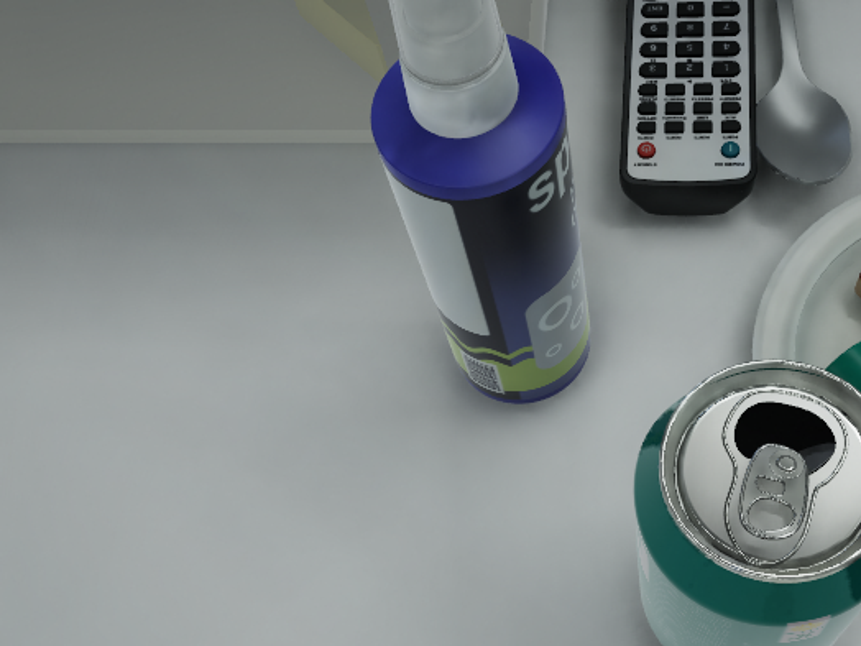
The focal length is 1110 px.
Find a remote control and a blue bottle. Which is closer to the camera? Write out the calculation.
Remote control: pixel (697, 64), depth ≈ 42.5 cm
Blue bottle: pixel (523, 316), depth ≈ 33.9 cm
Compare the depths: 33.9 < 42.5
Closer: blue bottle
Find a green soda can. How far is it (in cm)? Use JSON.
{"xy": [792, 512], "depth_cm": 24.9}
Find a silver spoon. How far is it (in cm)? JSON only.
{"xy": [799, 145], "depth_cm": 42.7}
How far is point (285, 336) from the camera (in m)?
0.422
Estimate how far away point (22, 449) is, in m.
0.413
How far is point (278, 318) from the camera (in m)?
0.425
